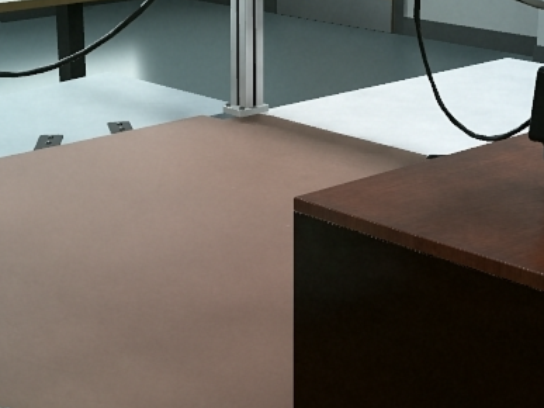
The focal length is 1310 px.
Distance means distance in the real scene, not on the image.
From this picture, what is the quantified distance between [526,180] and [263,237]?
0.566 meters

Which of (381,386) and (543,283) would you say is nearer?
(543,283)

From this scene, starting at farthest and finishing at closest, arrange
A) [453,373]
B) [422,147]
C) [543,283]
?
[422,147], [453,373], [543,283]

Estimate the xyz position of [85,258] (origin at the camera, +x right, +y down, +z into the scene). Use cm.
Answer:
(-22.0, 6.4, 153.5)

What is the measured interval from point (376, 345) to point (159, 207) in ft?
2.476

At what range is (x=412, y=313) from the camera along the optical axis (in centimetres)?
97.4

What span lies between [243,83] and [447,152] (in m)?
0.380

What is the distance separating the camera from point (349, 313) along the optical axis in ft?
3.366

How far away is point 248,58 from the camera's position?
85.21 inches

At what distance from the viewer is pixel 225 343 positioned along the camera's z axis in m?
1.293

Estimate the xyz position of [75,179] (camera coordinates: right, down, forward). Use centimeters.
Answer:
(-27.9, -3.5, 185.1)

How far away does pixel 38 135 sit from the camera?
2.224 meters

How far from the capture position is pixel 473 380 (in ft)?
3.094

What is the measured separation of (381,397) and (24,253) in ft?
2.162

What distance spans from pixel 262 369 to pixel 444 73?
143.5cm

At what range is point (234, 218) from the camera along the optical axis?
5.497ft

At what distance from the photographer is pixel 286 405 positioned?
1.162m

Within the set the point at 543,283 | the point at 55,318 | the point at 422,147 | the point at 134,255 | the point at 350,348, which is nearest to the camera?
the point at 543,283

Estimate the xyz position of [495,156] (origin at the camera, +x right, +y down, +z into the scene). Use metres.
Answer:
(0.197, -0.042, 1.160)

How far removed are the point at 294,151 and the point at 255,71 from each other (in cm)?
24.7

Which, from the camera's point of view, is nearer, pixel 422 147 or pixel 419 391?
pixel 419 391

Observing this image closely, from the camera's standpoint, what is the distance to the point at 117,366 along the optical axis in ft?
4.078

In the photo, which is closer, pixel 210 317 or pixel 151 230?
pixel 210 317
